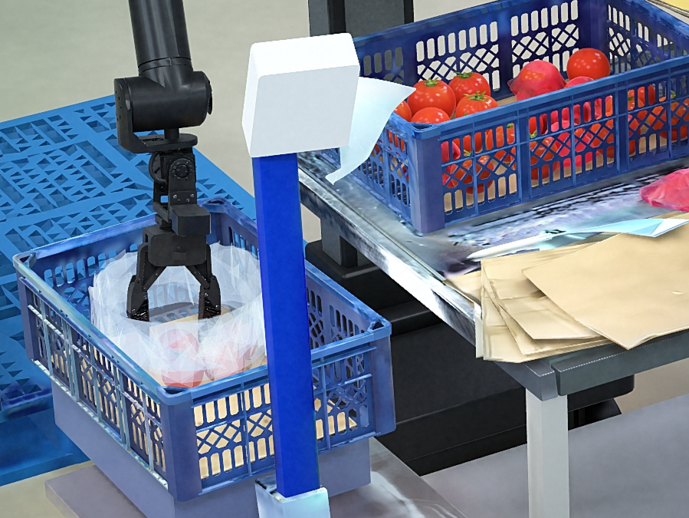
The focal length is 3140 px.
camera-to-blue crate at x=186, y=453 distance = 13.4ft
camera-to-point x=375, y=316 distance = 13.8ft
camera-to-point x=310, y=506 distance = 13.4ft
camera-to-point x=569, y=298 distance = 13.2ft
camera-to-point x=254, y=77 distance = 12.5ft
